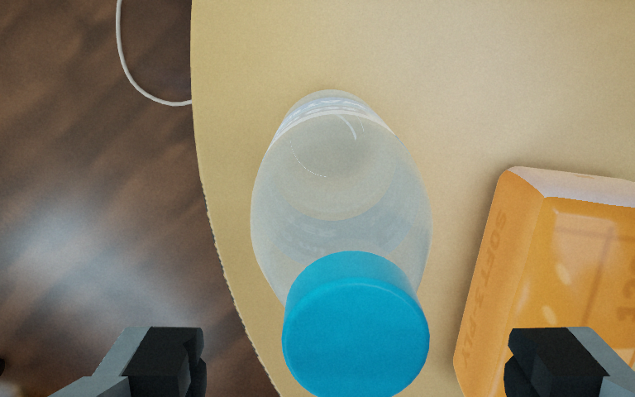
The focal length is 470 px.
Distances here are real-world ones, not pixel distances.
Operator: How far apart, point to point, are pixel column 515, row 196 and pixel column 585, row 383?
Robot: 21.8 cm
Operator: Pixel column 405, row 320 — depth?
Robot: 9.4 cm
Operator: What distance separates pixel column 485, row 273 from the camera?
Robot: 30.7 cm
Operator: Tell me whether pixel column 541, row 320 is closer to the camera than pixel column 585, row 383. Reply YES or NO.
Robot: NO
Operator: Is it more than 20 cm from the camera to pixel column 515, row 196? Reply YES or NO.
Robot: YES
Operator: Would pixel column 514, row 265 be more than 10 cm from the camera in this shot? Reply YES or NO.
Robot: YES
